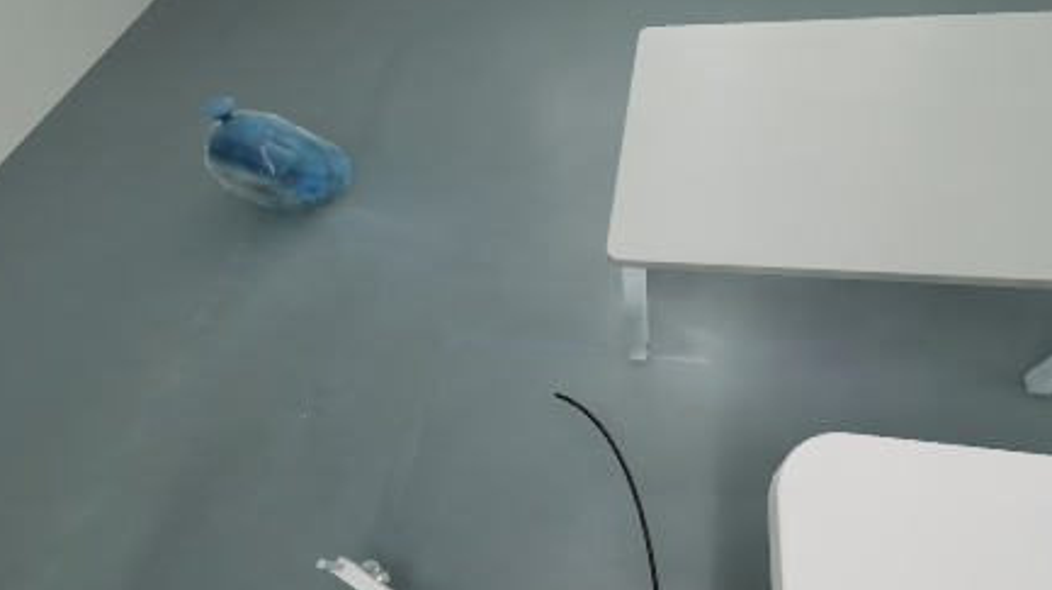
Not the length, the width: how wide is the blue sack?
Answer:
~22.7 cm
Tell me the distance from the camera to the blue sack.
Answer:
~130.8 cm
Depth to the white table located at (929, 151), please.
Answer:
~75.8 cm
